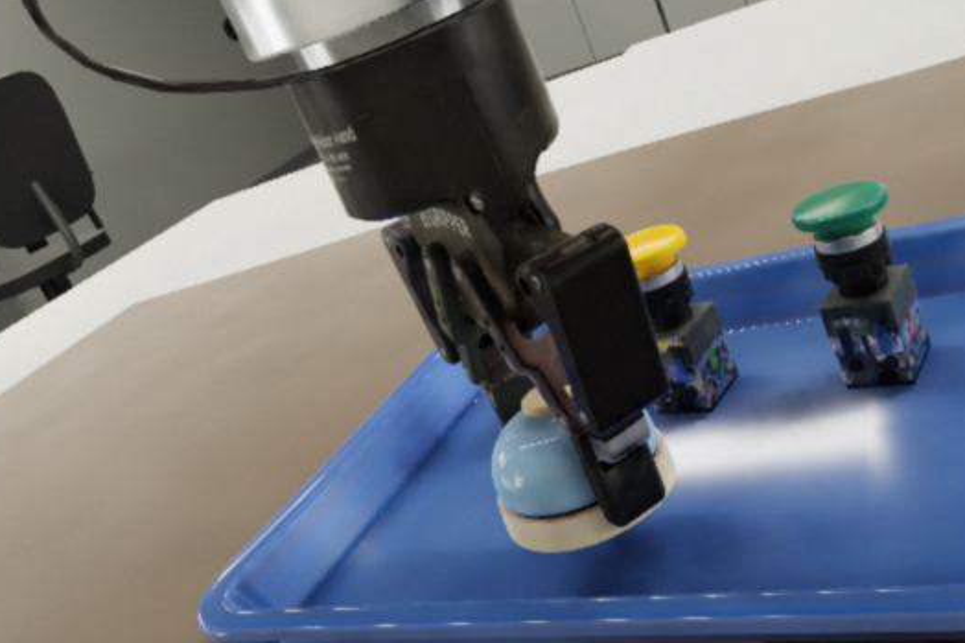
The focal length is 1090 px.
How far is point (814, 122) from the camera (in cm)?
82.6
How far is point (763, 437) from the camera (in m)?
0.438
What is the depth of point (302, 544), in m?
0.468
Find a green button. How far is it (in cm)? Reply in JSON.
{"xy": [853, 262], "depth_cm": 42.1}
